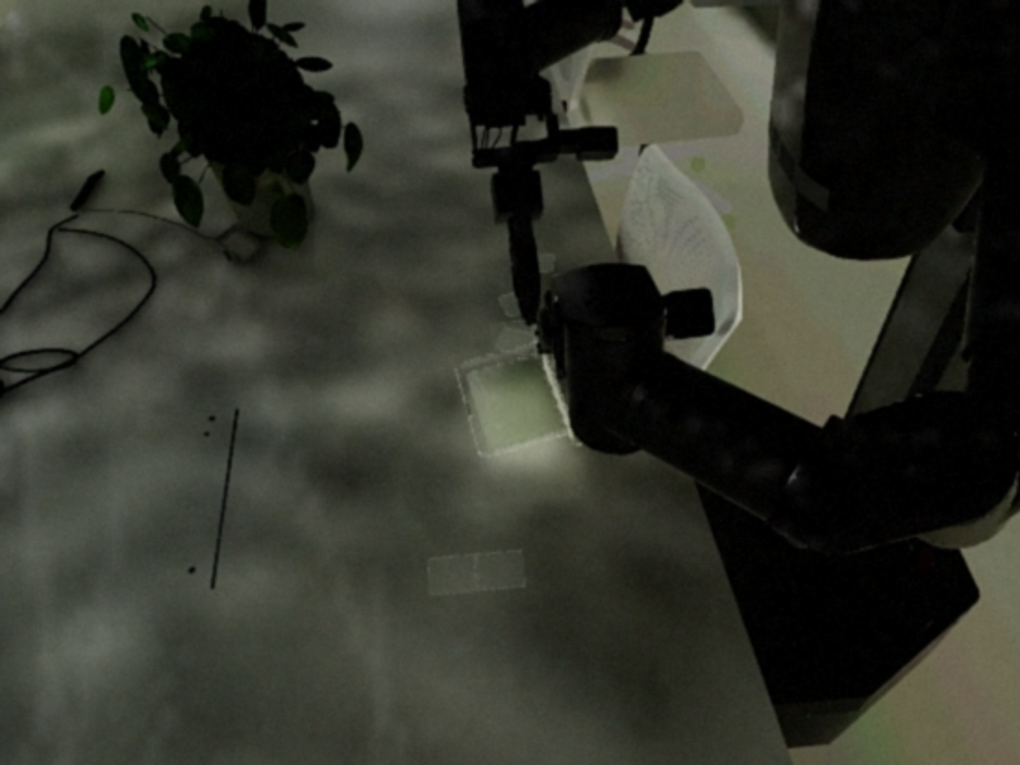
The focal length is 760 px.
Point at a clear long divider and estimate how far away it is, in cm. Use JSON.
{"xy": [510, 565], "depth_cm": 87.5}
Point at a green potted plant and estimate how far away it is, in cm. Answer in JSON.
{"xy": [243, 132], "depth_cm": 110.2}
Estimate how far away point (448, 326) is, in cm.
113.4
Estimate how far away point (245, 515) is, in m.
0.911
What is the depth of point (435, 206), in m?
1.332
